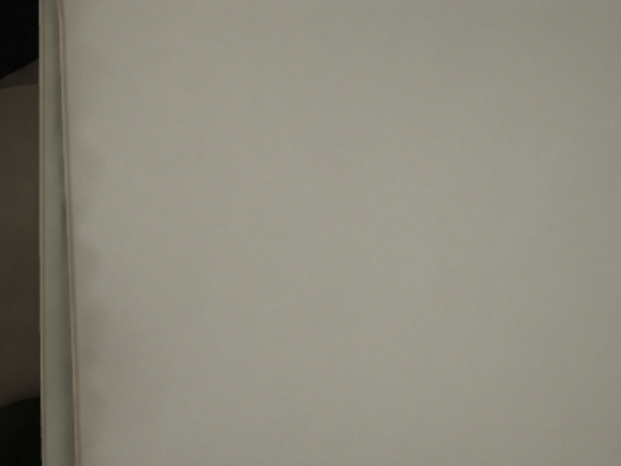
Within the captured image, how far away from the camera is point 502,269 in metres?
0.15

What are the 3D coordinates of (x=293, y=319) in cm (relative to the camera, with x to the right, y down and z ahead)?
(-0.3, 1.4, 15.6)

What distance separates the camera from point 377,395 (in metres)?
0.16

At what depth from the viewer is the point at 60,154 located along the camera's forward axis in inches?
6.08

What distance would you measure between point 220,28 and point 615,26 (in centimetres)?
6.1

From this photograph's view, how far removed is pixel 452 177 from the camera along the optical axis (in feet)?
0.50

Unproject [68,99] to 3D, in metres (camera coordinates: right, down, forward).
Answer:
(-0.038, -0.021, 0.149)

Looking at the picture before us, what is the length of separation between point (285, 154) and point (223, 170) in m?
0.01

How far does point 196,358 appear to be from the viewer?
0.16m

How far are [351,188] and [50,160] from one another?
0.05 metres

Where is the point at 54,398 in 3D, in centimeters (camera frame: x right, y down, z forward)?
(-4.5, 2.9, 16.3)

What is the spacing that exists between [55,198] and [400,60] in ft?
0.20

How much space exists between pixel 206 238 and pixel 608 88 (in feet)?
0.22

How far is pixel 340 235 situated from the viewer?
153mm

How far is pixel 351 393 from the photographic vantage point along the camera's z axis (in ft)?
0.52

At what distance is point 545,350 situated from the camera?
0.16m

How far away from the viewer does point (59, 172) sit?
0.15 m

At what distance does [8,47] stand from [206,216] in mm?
558
